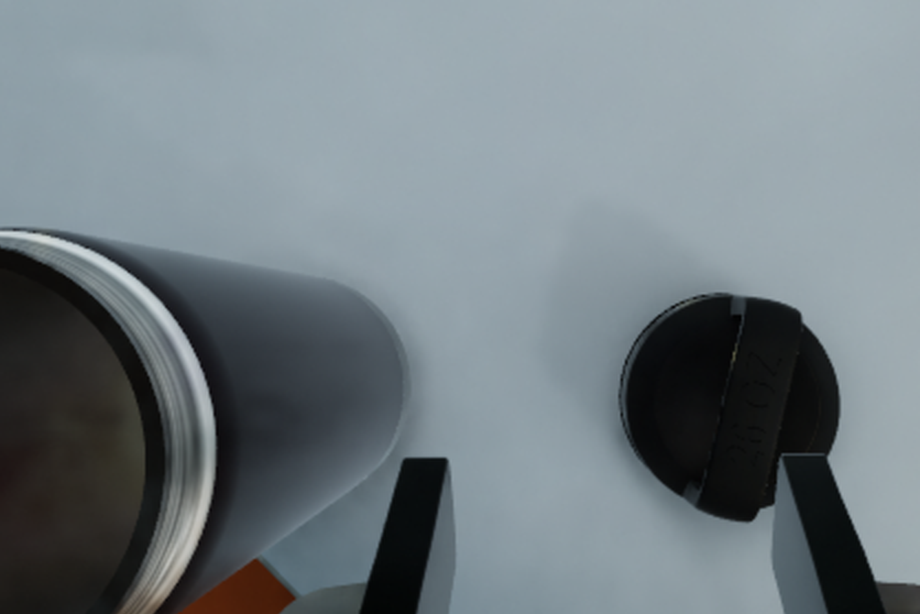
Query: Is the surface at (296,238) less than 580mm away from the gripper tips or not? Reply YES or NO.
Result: YES
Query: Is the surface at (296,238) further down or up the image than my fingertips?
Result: up
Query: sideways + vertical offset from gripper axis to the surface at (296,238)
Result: left: 118mm / down: 43mm
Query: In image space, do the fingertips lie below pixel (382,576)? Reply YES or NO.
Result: NO
